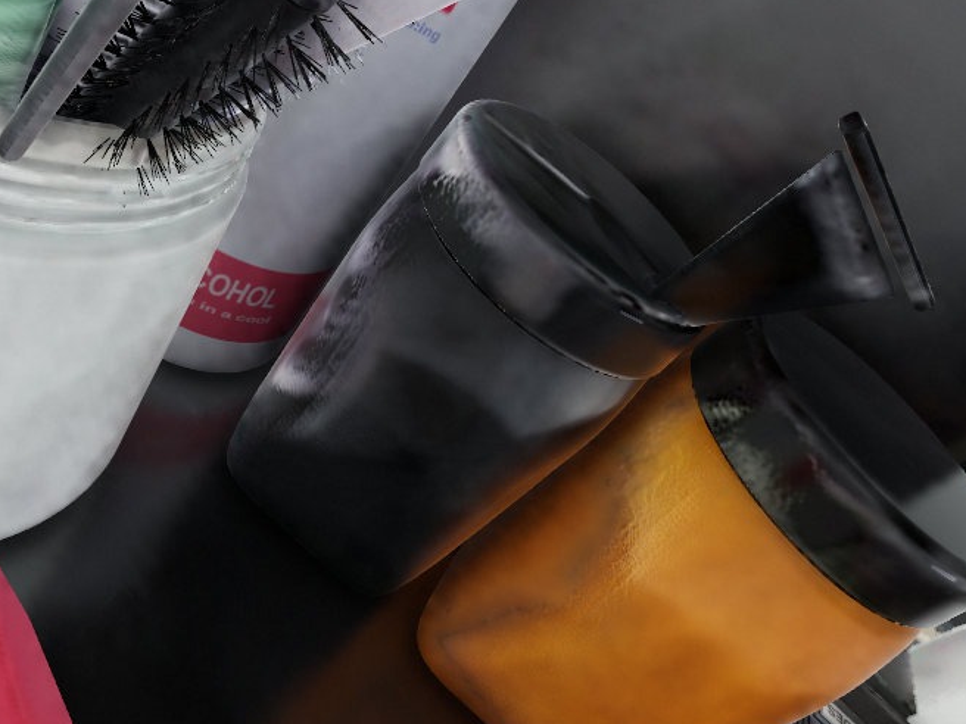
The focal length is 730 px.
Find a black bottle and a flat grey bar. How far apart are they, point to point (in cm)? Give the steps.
Black bottle: at (433, 373), depth ≈ 18.6 cm
Flat grey bar: at (100, 13), depth ≈ 8.3 cm
Offset in the image plane ≈ 5.7 cm
Depth offset = 18.6 − 8.3 = 10.3 cm
Straight-line distance = √(offset in the image plane² + depth offset²) = √(5.7² + 10.3²) = 11.8 cm
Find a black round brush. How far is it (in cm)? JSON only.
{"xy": [215, 11], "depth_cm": 9.2}
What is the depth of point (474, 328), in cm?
18.1
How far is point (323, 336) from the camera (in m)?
0.202
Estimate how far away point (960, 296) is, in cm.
23.3
